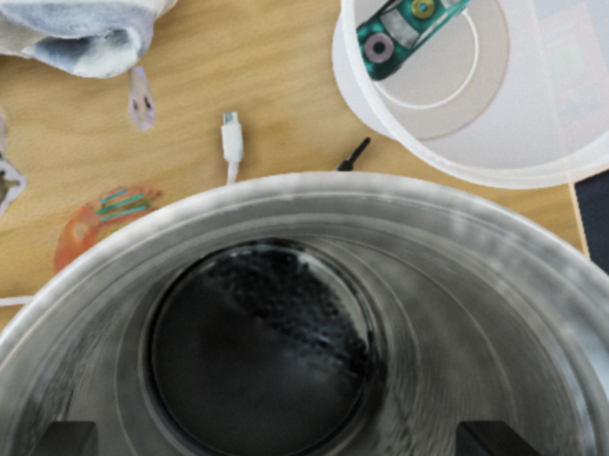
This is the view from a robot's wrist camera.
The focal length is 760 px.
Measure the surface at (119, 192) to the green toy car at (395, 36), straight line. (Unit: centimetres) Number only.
15.0
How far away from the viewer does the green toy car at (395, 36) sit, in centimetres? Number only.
35.8
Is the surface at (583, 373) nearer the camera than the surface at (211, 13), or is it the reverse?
surface at (583, 373)
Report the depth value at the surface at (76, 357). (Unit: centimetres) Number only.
11.5
